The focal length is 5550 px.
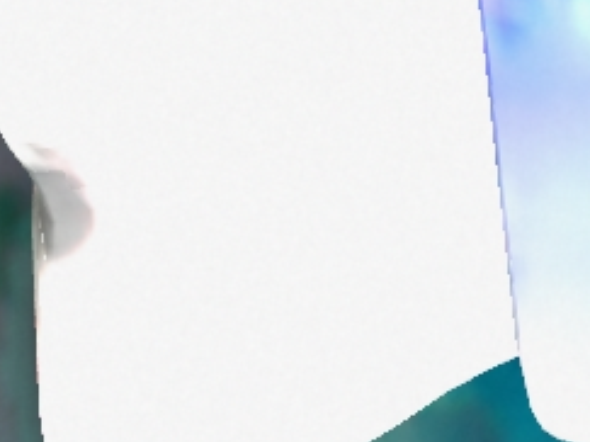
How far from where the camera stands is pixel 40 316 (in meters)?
0.640

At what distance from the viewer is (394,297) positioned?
2.205ft

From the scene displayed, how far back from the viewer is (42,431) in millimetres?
656

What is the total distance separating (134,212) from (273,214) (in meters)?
0.016

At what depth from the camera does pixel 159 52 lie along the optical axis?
2.026ft

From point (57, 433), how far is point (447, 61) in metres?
0.067

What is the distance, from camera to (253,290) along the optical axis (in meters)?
0.644

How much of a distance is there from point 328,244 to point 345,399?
0.090 feet

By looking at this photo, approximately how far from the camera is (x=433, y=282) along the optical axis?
678 millimetres

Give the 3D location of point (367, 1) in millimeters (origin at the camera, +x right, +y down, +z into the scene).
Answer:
(8, -25, 643)

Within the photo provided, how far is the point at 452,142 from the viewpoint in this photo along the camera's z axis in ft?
2.207

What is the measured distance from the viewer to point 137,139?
623mm

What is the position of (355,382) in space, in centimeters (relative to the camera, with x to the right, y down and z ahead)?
(0.7, 2.0, 67.5)

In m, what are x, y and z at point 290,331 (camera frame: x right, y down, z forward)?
(-0.001, 0.013, 0.655)

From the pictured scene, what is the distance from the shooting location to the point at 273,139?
0.636 m
